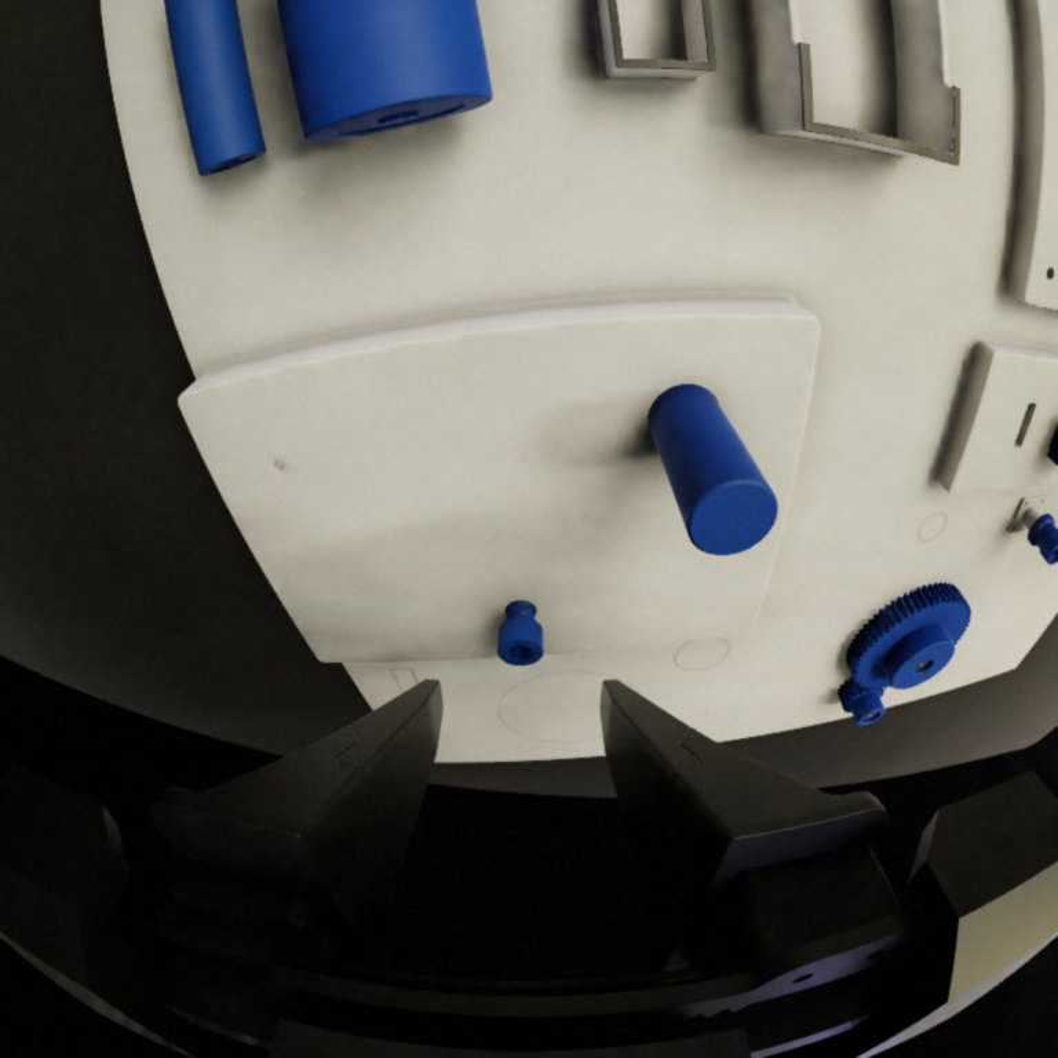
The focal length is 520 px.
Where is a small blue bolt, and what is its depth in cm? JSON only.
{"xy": [520, 626], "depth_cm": 13.8}
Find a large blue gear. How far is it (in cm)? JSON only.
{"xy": [912, 641], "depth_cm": 16.7}
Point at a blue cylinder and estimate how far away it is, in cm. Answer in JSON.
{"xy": [739, 517], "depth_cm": 8.1}
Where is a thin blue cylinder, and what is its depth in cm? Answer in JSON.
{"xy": [227, 86], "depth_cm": 6.1}
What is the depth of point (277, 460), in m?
0.118
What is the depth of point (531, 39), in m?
0.068
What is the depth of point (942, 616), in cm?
16.5
